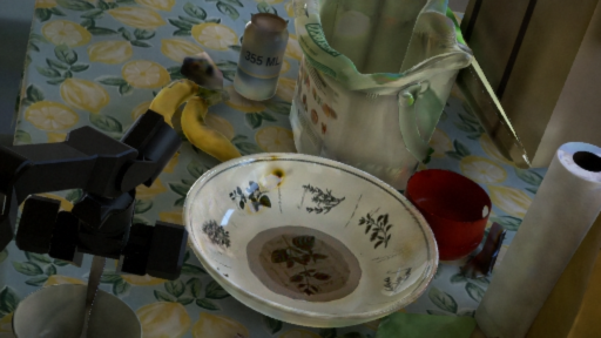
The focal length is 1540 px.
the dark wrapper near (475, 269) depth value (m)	2.1
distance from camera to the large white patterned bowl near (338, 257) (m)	2.0
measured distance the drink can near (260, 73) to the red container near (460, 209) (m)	0.4
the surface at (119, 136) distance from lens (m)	2.2
